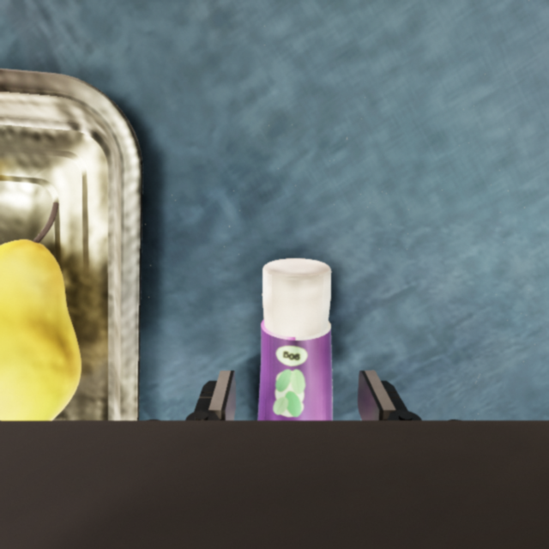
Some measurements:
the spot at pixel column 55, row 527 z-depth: 1in
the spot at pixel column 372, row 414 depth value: 7in
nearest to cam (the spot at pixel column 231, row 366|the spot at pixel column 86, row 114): The spot at pixel column 86, row 114
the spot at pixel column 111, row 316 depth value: 9in
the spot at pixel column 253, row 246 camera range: 8in
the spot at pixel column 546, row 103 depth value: 8in
